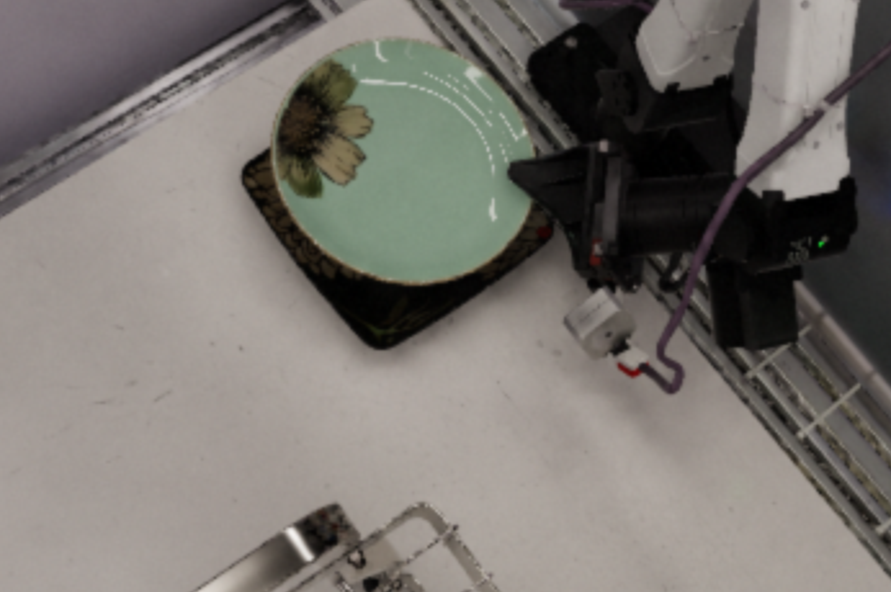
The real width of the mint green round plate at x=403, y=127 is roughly 7.3 inches.
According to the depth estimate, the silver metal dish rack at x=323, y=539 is 26.3 inches from the camera.
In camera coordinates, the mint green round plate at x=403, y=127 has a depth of 43.7 inches.
